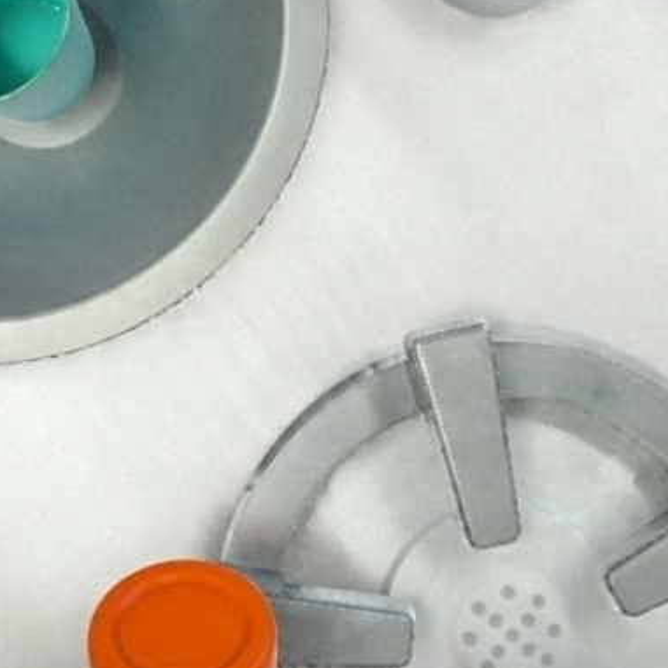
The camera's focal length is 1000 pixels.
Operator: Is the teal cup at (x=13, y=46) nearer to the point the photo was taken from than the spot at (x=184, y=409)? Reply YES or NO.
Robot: NO.
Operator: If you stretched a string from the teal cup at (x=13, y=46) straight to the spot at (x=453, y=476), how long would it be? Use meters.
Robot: That's roughly 0.18 meters.
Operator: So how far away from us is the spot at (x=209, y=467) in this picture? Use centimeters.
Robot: I'd say 24 centimeters.
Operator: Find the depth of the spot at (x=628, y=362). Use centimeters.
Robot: That's 25 centimeters.
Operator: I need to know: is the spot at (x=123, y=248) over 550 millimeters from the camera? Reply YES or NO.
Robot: NO.
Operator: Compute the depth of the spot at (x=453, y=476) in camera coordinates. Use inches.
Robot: Roughly 9 inches from the viewpoint.
